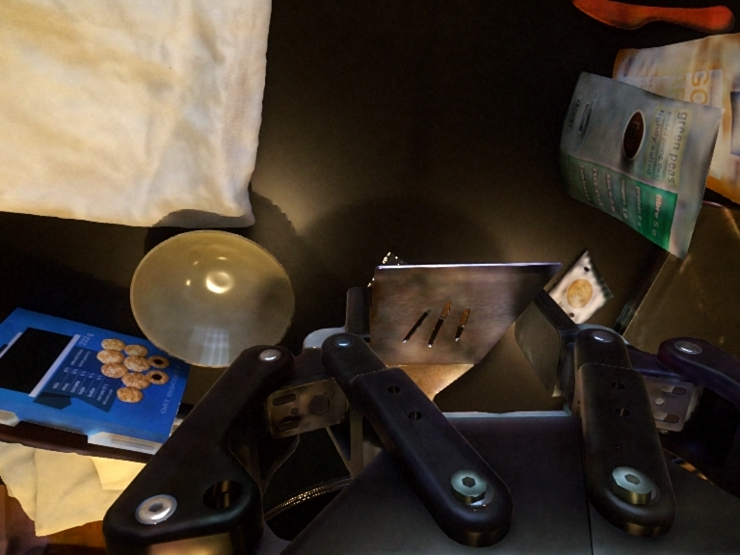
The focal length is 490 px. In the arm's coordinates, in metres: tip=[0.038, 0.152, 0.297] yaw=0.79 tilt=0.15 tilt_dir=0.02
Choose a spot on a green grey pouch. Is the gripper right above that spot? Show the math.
Green grey pouch: at (651, 185)
Where the gripper would land: (343, 120)
Offset right in the picture ≈ 0.245 m
Offset up in the picture ≈ -0.032 m
Picture right, in the arm's axes = (cos(yaw), sin(yaw)) = (cos(0.79), sin(0.79)) = (0.704, 0.710)
Picture up, in the arm's axes = (-sin(yaw), cos(yaw)) = (-0.710, 0.704)
Move = offset right × picture right + offset up × picture up = 0.245 × (0.704, 0.710) + (-0.032) × (-0.710, 0.704) = (0.195, 0.151) m
Target = tip + move = (0.038, 0.152) + (0.195, 0.151) = (0.233, 0.303) m
Distance to move = √(0.195² + 0.151²) = 0.247 m
Lined up (within 0.02 m)? 0.247 ≥ 0.02, so no
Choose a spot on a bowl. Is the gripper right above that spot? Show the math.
Bowl: at (211, 308)
Where the gripper would land: (343, 120)
Offset right in the picture ≈ -0.161 m
Offset up in the picture ≈ -0.207 m
Picture right, in the arm's axes = (cos(yaw), sin(yaw)) = (cos(0.79), sin(0.79)) = (0.704, 0.710)
Picture up, in the arm's axes = (-sin(yaw), cos(yaw)) = (-0.710, 0.704)
Move = offset right × picture right + offset up × picture up = -0.161 × (0.704, 0.710) + (-0.207) × (-0.710, 0.704) = (0.034, -0.260) m
Target = tip + move = (0.038, 0.152) + (0.034, -0.260) = (0.072, -0.108) m
Distance to move = √(0.034² + (-0.260)²) = 0.262 m
Lined up (within 0.02 m)? 0.262 ≥ 0.02, so no
